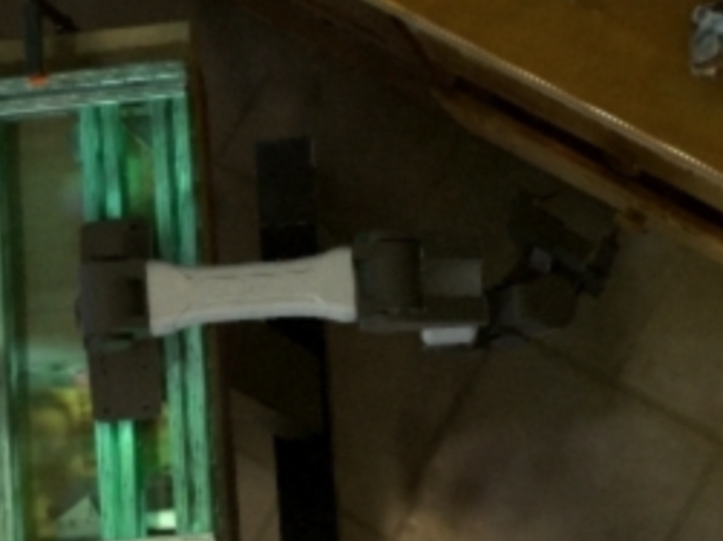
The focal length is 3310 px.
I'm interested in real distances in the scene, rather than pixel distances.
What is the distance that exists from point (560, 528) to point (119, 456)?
0.865 m

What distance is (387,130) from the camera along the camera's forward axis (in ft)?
13.383

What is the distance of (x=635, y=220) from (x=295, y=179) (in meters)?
0.448

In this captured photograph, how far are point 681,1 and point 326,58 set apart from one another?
3.363 ft

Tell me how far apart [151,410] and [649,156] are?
0.627 metres

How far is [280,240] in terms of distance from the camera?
3951 millimetres

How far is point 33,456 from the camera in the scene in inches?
129.75

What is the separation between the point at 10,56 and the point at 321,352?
0.713 metres

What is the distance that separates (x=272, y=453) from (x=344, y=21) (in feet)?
1.773

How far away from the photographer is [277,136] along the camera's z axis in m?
4.104

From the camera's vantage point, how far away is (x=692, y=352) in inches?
156.18

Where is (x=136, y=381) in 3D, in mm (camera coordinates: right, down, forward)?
(-219, 108, 3241)

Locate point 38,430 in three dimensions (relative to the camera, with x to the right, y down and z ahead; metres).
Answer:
(-0.320, 0.159, 3.299)

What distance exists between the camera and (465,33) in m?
3.177

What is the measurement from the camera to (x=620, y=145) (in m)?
3.521

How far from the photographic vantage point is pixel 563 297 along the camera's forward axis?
335.5 centimetres

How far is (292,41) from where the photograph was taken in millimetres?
4119

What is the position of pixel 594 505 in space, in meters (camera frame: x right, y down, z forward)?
(0.280, 0.282, 3.960)
